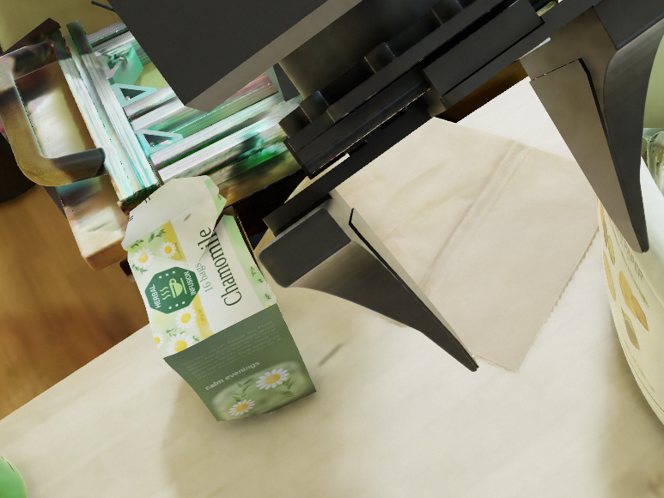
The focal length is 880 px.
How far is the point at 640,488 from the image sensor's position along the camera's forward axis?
48.6 cm

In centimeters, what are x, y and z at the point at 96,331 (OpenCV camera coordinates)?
(-45.7, 16.1, 172.6)

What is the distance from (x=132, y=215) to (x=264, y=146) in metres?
0.345

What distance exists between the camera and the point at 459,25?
7.91 inches

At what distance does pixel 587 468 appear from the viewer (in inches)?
19.63

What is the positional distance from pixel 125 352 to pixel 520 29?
0.463m

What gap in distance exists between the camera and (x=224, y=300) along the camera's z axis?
0.481 meters

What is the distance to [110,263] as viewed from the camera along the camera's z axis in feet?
2.744

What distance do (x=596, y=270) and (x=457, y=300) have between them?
93mm

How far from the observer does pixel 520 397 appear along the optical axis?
0.531m

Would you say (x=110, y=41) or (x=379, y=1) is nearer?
(x=379, y=1)

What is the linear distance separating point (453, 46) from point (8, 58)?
2.630ft

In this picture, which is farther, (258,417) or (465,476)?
(258,417)

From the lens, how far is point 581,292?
563mm

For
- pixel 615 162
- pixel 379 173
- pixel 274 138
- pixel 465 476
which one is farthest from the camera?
pixel 274 138

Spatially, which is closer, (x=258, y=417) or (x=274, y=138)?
(x=258, y=417)

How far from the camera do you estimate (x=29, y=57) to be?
3.020ft

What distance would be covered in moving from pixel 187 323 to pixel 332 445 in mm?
127

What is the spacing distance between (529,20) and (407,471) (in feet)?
1.208

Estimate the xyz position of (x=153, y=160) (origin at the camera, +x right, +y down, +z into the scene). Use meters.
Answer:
(-0.165, -0.081, 0.820)

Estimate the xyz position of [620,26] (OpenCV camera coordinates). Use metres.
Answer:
(0.067, -0.051, 0.200)

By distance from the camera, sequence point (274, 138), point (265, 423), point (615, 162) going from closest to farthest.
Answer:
1. point (615, 162)
2. point (265, 423)
3. point (274, 138)

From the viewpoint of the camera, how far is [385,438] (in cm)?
53.4
